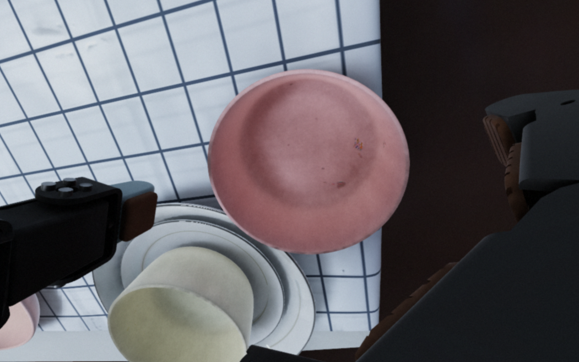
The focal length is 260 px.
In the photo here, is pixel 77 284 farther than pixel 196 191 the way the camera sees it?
Yes

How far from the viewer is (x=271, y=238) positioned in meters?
0.169

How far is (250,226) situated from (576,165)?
0.481ft

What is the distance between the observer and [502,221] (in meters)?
0.998

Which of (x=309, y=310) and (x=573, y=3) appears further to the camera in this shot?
(x=573, y=3)

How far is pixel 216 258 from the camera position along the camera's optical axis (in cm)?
21.2

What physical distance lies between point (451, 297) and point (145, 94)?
0.216 meters

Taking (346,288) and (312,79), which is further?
(346,288)

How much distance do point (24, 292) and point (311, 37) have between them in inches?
6.96

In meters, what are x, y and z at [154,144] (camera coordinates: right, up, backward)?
(-0.111, 0.031, -0.202)

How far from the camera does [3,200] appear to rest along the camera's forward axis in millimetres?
242

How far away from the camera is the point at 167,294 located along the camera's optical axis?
250 millimetres

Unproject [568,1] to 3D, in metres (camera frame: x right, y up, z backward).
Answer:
(0.733, 0.476, -0.705)

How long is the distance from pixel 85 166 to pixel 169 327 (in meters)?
0.168

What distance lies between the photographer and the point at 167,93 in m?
0.184

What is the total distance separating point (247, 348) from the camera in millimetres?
192

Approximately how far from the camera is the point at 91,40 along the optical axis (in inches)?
6.76

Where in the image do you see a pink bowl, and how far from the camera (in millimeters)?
[302, 166], 197 millimeters
